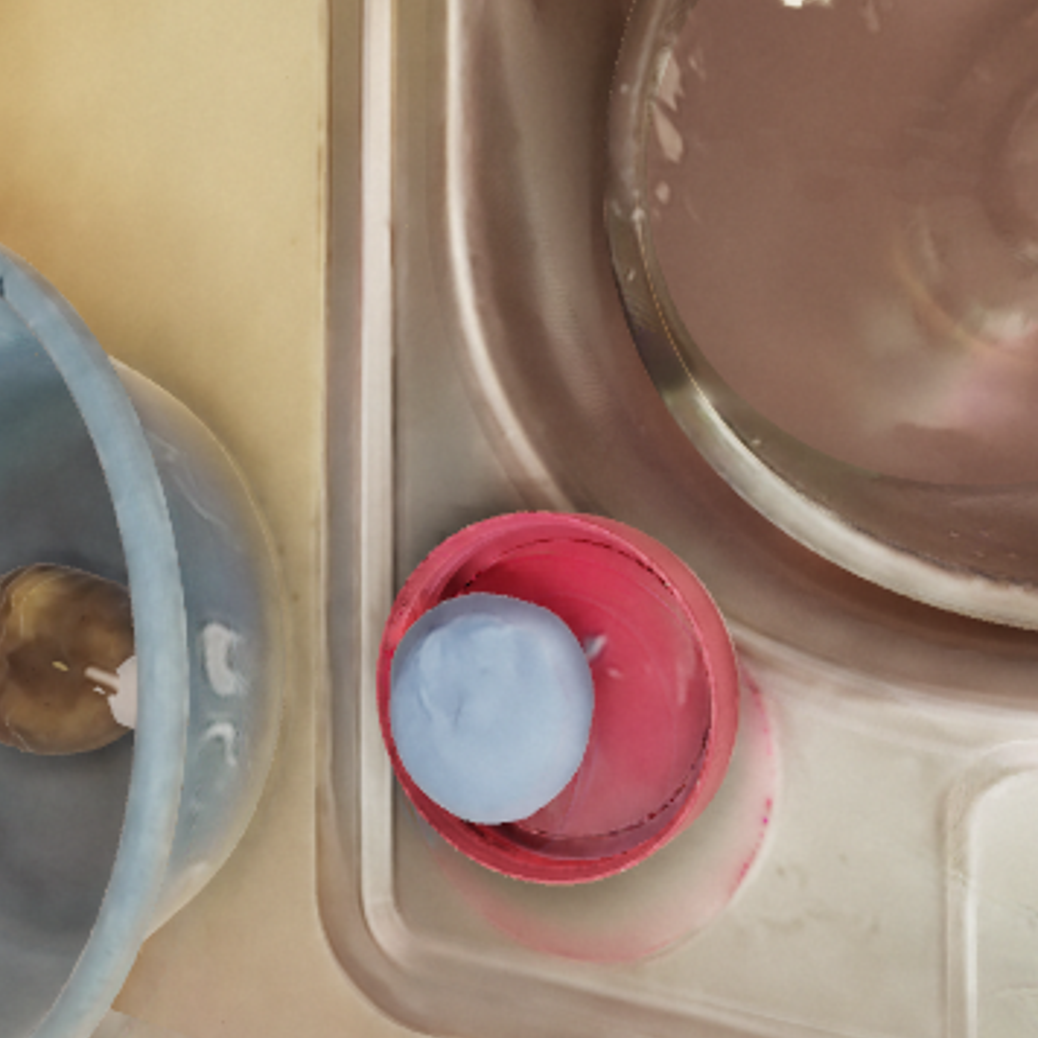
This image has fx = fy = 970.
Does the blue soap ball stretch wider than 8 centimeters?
no
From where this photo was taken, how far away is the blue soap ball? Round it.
That's 23 centimeters.
